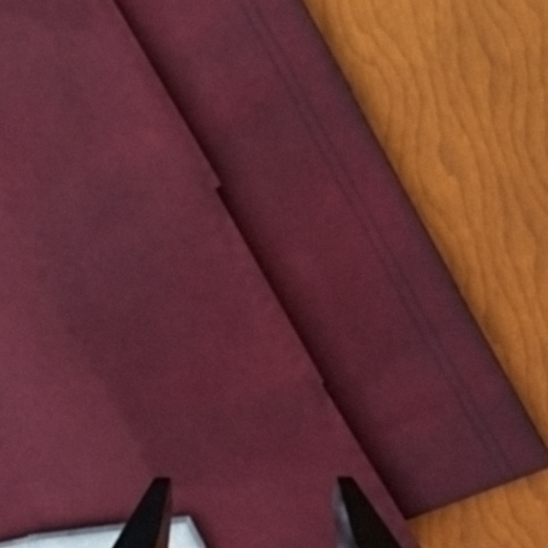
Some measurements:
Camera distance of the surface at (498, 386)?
Around 183 millimeters.
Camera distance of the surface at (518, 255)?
Around 175 millimeters.
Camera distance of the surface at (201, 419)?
Around 189 millimeters.
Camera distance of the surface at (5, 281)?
Around 187 millimeters.
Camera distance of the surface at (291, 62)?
Around 162 millimeters.
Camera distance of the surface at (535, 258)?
Around 175 millimeters.
